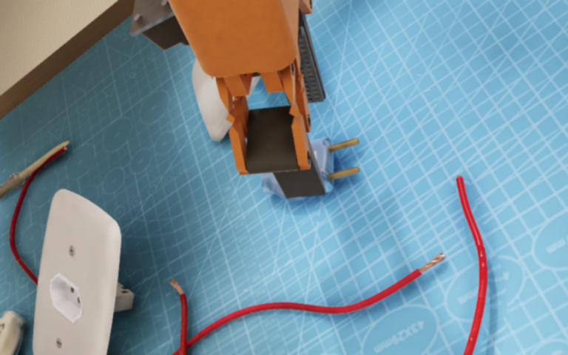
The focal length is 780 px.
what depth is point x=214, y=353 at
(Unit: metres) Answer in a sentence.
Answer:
The photo places point x=214, y=353 at a depth of 0.448 m.
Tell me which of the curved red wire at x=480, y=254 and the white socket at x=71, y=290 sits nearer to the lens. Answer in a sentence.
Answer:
For the curved red wire at x=480, y=254 versus the white socket at x=71, y=290, closer to the camera is the curved red wire.
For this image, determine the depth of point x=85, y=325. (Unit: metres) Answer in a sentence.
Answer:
The range from the camera to point x=85, y=325 is 0.468 m.
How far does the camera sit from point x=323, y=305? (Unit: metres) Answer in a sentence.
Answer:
Point x=323, y=305 sits 0.422 m from the camera.
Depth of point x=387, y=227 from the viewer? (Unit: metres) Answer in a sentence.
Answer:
From the lens, point x=387, y=227 is about 0.421 m away.
